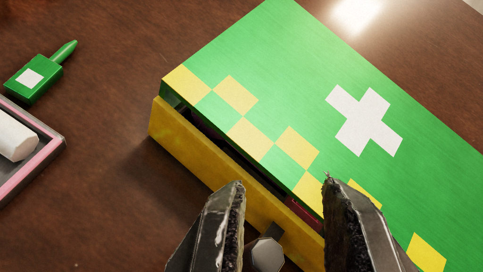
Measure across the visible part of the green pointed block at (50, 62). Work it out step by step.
Real size: about 5.0 cm
Edge pixels: (15, 97), (74, 40)
Size in the image = sqrt((74 - 15)^2 + (97 - 40)^2) = 82 px
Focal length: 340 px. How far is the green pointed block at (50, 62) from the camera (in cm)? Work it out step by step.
Depth = focal length * real size / size in the image = 340 * 5.0 / 82 = 20.7 cm
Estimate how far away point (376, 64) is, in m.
0.305
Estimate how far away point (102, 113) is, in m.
0.204
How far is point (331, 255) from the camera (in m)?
0.102
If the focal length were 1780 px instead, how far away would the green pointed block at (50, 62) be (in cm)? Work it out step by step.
Depth = focal length * real size / size in the image = 1780 * 5.0 / 82 = 108.5 cm
